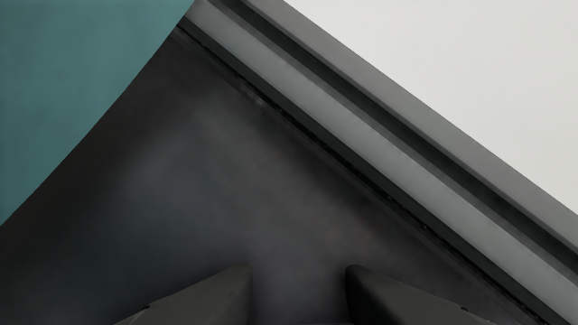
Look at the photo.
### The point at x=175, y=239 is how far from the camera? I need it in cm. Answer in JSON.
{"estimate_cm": 8.5}

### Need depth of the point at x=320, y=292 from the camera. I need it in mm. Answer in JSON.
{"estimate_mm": 82}

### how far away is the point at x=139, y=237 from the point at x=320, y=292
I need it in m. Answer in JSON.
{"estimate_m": 0.047}

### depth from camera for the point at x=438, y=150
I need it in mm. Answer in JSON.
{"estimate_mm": 72}

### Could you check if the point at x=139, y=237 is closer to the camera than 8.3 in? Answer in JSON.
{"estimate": true}

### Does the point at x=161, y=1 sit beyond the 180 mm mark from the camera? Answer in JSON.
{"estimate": false}

